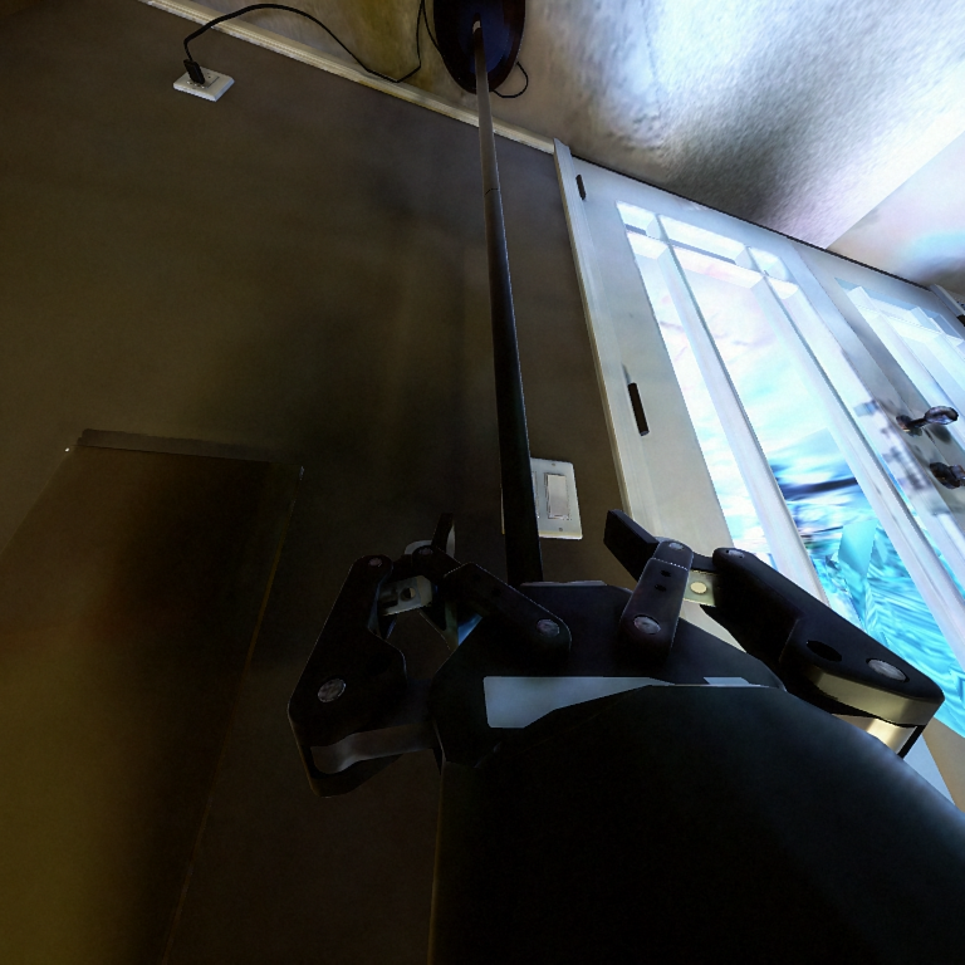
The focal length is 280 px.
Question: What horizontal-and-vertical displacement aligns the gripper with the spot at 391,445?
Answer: left by 0.140 m and up by 0.002 m

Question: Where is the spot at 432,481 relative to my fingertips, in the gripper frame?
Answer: left by 0.086 m, down by 0.041 m and forward by 0.190 m

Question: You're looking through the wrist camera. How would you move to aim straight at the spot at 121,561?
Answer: left by 0.347 m and down by 0.073 m

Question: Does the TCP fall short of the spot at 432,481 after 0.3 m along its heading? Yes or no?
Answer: no

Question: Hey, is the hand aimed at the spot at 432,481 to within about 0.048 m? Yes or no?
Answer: no

